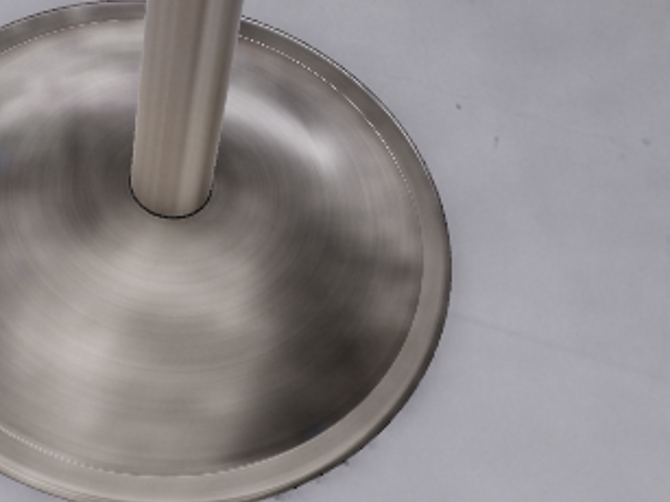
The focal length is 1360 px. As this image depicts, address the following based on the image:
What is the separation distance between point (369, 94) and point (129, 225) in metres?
0.09

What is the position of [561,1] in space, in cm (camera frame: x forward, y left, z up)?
(40.9, -6.8, 7.5)

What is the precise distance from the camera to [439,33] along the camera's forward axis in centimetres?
39.4

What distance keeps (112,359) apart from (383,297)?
6.9 cm

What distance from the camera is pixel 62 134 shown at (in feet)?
1.08

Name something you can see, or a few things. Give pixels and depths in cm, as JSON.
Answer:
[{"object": "steel utensil stand", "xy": [177, 343], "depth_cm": 30.9}]

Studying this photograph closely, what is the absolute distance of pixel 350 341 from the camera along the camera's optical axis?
0.33 meters

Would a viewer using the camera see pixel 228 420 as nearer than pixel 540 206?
Yes

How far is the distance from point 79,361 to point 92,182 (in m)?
0.04

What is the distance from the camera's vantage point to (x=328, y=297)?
32.5 centimetres

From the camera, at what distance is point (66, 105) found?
335 millimetres

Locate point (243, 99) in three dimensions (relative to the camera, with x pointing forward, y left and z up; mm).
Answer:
(346, 23, 38)

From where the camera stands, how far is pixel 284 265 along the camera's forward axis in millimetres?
323

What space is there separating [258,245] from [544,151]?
9.9 centimetres

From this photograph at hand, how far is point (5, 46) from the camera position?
359mm

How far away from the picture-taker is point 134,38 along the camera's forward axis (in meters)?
0.36
